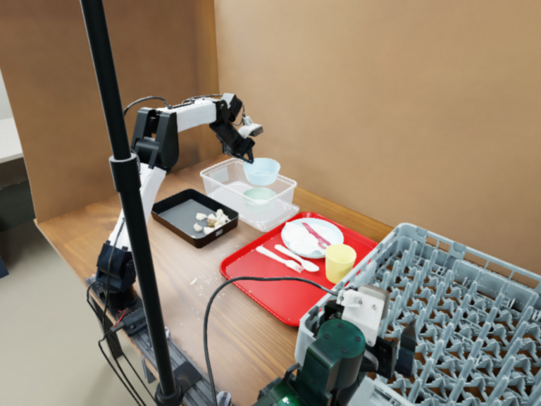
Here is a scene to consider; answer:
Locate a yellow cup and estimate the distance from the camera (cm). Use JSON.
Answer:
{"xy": [338, 261], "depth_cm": 93.2}

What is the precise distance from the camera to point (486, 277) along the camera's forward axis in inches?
34.38

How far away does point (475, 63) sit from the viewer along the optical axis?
824 millimetres

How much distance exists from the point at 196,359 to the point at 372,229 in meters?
0.676

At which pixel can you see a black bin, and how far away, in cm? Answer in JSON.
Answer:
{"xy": [184, 206], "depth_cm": 121.0}

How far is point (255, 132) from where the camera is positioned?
108.7cm

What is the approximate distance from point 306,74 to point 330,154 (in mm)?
277

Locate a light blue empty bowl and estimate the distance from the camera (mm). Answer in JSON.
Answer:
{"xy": [262, 173], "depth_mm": 1164}

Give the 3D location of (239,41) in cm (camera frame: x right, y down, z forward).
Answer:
(-11.8, -61.2, 129.7)

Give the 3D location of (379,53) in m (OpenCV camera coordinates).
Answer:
(0.300, -0.414, 0.965)

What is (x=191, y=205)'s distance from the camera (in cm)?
121.9

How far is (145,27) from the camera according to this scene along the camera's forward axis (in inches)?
45.42

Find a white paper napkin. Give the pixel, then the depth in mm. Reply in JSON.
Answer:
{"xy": [296, 240], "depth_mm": 1011}

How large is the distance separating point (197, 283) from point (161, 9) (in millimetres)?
945

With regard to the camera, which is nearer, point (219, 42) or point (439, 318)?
point (439, 318)

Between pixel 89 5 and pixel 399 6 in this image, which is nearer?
pixel 89 5

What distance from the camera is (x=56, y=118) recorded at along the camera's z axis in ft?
3.424

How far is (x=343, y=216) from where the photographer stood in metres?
1.184

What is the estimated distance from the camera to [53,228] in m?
1.090

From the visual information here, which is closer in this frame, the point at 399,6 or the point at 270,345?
the point at 270,345

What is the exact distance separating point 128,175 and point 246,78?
3.457 ft
